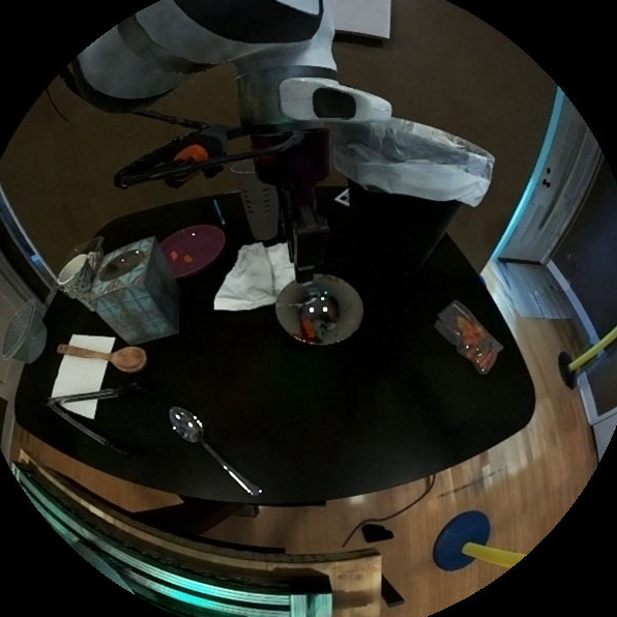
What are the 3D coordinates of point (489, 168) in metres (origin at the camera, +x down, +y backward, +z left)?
(-0.195, -0.213, -0.256)

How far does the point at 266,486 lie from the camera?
0.224 metres

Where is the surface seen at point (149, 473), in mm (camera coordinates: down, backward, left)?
(233, -211, 220)

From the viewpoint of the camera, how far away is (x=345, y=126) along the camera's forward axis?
25.0cm

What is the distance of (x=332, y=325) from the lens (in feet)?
1.199

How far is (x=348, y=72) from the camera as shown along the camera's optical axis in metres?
0.396

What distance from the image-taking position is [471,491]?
0.662 meters

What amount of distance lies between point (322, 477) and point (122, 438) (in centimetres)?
30.1

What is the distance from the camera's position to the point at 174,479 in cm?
21.3

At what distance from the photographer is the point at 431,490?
0.705 meters

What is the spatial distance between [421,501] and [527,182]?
153.1 cm

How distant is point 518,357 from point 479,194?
12.86 inches

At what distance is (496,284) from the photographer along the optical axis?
58.31 inches

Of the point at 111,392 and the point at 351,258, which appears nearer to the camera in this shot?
the point at 111,392

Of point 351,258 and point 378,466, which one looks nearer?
point 378,466

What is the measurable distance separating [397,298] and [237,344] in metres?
0.290

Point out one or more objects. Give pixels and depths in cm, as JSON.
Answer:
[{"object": "white bin liner", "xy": [422, 165], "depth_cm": 21.9}, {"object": "empty clear plastic container", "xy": [42, 333], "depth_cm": 29.9}, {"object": "patterned tissue box", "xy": [136, 302], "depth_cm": 26.8}, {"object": "small bowl", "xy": [345, 319], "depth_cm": 35.7}, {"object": "purple plate", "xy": [191, 241], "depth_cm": 50.4}]
